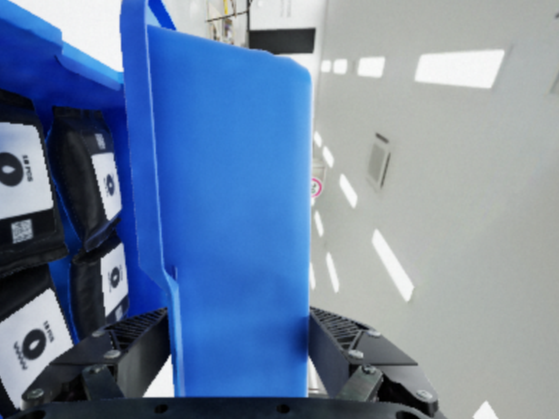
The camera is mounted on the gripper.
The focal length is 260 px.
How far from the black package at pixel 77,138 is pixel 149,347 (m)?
They're about 0.195 m apart.
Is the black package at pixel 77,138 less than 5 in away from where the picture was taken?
No.
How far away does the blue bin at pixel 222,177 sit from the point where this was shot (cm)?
The camera is 11.3 cm from the blue bin at pixel 222,177.
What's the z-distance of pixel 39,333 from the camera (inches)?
That's 7.1 in.
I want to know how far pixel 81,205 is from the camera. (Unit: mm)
Somewhere near 214 mm.
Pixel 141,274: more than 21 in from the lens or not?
No.
